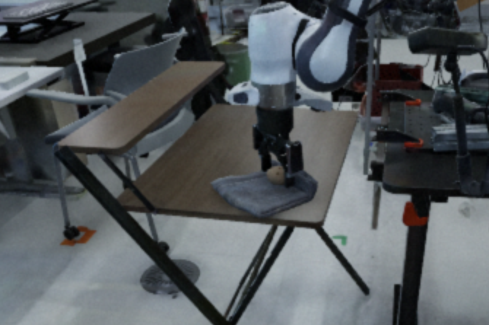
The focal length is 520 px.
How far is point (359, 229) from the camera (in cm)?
229.5
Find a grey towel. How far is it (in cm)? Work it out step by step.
Pixel: (254, 184)
Endpoints: (224, 200), (318, 184)
Apparent span = sqrt((318 - 224)^2 + (200 - 184)^2) = 95 px
Physical span ≈ 19.4 cm
Distance from the camera = focal length * physical span / apparent span = 520 * 19.4 / 95 = 106.2 cm
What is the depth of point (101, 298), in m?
1.935
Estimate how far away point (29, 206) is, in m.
2.550
